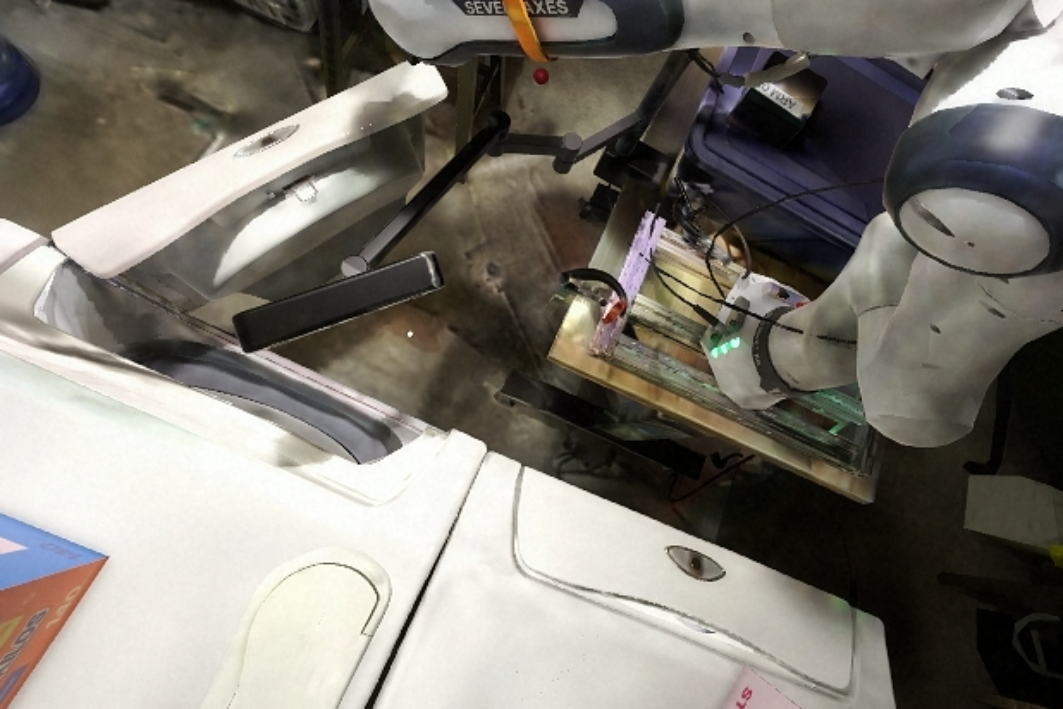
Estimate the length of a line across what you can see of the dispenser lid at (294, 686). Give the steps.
Real span ≈ 11.0 cm
Endpoints: (244, 662), (338, 708)
Span in pixels = √((338 − 244)² + (708 − 662)²) = 105 px
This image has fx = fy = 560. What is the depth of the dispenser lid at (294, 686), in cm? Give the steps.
Depth = focal length × real span ÷ span in pixels = 560 × 11.0 ÷ 105 = 58.7 cm
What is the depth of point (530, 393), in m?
1.508
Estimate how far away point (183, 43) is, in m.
1.645
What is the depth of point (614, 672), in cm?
68.7
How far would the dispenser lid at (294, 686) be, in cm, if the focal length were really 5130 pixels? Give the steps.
Depth = focal length × real span ÷ span in pixels = 5130 × 11.0 ÷ 105 = 537.4 cm
